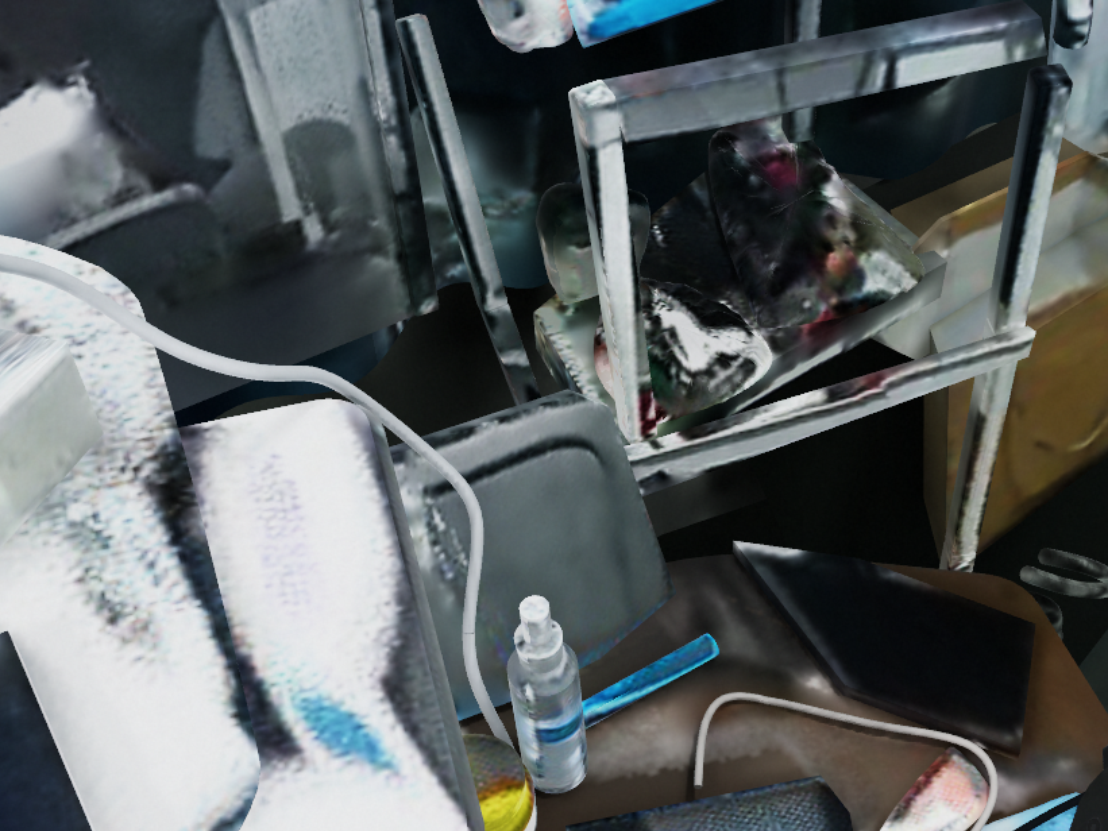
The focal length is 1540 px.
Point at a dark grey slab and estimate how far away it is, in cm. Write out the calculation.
Location: (863, 638)
Edge pixels: (765, 594), (1026, 692)
Apparent size = sqrt((1026 - 765)^2 + (692 - 594)^2) = 279 px
True size ≈ 13.5 cm
Depth = focal length * true size / apparent size = 1540 * 13.5 / 279 = 74.5 cm
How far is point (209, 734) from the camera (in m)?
0.477
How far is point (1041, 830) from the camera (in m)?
0.683
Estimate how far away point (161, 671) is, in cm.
49.0
